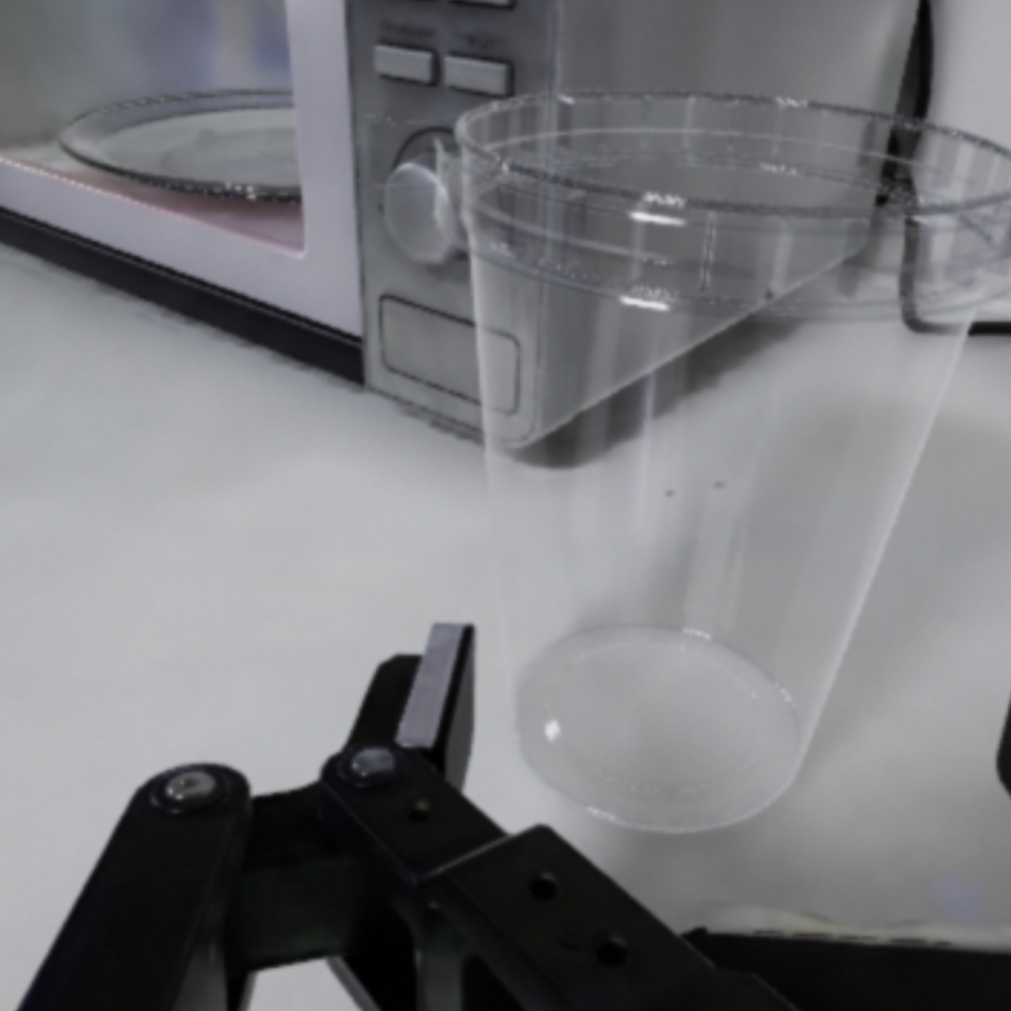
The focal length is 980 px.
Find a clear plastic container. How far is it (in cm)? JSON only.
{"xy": [621, 314], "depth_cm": 14.1}
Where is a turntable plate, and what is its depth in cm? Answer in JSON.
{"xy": [173, 127], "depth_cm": 55.6}
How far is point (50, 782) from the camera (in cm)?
21.3
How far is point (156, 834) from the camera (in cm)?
9.5
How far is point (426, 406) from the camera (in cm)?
33.7
